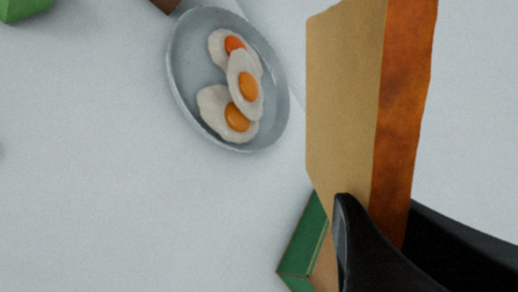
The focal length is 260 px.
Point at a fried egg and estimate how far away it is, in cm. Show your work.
Position in the image: (220, 116)
Opposite edges: (202, 88), (248, 140)
Apparent size = √((248 − 202)² + (140 − 88)²) = 69 px
True size ≈ 8.0 cm
Depth = focal length × true size / apparent size = 260 × 8.0 / 69 = 30.1 cm
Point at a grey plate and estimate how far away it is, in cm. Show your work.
Position in the image: (183, 46)
Opposite edges: (191, 8), (262, 150)
Apparent size = √((262 − 191)² + (150 − 8)²) = 159 px
True size ≈ 18.0 cm
Depth = focal length × true size / apparent size = 260 × 18.0 / 159 = 29.4 cm
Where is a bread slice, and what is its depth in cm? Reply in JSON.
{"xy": [369, 103], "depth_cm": 8.7}
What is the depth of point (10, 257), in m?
0.156
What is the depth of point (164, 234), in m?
0.223
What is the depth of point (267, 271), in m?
0.294
